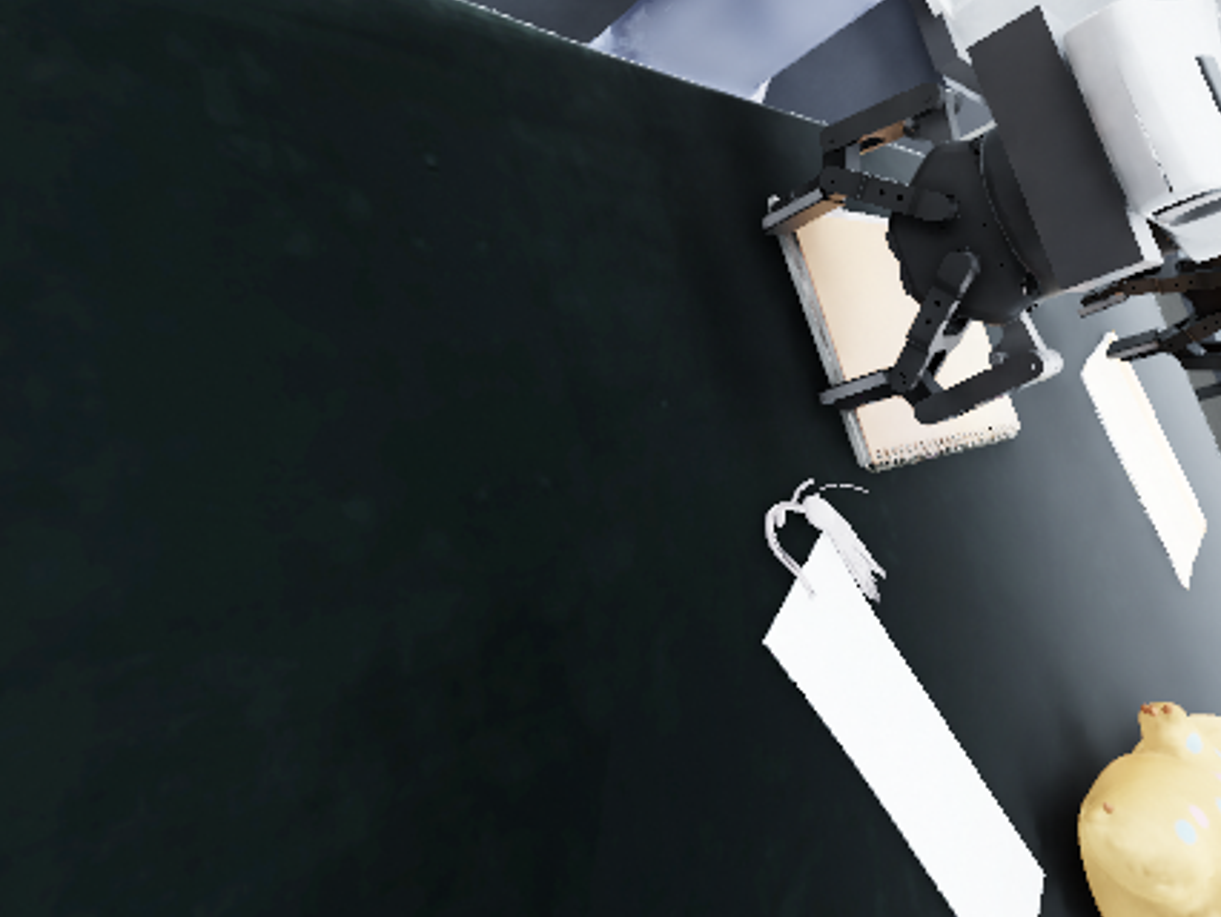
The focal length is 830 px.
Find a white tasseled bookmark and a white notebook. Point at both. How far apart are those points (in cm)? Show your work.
White tasseled bookmark: pixel (961, 838), depth ≈ 37.2 cm
White notebook: pixel (1162, 482), depth ≈ 77.6 cm
Offset across the image ≈ 37.4 cm
Depth offset = 77.6 - 37.2 = 40.4 cm
Distance = √(offset across the image² + depth offset²) = √(37.4² + 40.4²) = 55.1 cm
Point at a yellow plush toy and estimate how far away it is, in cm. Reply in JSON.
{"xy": [1165, 812], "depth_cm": 38.7}
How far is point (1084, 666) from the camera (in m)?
0.532
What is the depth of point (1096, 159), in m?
0.261
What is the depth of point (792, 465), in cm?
38.3
